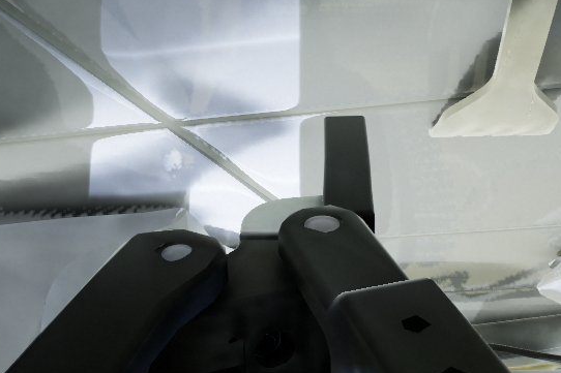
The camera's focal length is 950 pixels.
<question>Looking at the gripper, is the spot at (137,147) off to its left or its right? Reply in plain English.</question>
<answer>Should be left.</answer>
<question>In the gripper's frame, where vertically is the spot at (330,19) compared with the gripper's line of pointing (cm)? Reply in plain English.</question>
<answer>That's 2.1 cm up, gripper frame.</answer>
<question>Give me the side offset to the spot at (330,19), measured from the fingertips. (in cm) Reply in plain English.</question>
<answer>2.9 cm to the left.</answer>
